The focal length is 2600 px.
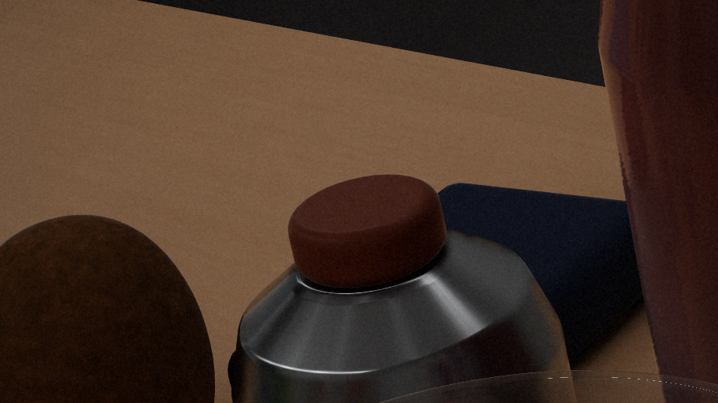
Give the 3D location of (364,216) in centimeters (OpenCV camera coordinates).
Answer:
(0.1, 0.3, 45.9)

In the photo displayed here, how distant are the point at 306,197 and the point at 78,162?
0.09 metres

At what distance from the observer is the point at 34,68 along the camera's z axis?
80.1 cm

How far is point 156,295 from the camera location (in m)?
0.52

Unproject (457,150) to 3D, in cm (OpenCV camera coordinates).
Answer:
(2.6, -1.3, 67.5)

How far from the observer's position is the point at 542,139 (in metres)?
0.67

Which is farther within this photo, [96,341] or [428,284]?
[96,341]

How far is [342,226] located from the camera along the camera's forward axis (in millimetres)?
457

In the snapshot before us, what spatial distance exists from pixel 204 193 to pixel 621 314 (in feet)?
0.51

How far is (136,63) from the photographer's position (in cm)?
78.6

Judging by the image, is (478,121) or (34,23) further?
(34,23)

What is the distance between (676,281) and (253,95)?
13.41 inches

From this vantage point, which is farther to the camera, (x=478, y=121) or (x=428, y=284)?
(x=478, y=121)

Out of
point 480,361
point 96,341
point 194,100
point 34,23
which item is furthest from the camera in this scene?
point 34,23

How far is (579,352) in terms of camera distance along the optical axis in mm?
555

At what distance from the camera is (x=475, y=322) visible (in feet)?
1.49

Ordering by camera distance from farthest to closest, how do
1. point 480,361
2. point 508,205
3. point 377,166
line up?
point 377,166 → point 508,205 → point 480,361

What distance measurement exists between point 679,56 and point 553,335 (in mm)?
90

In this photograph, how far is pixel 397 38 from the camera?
134.1 cm

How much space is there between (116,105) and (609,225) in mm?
230

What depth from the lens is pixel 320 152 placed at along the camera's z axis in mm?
693

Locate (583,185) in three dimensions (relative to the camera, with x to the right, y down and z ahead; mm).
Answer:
(55, -4, 639)

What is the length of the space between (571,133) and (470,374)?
0.743 ft
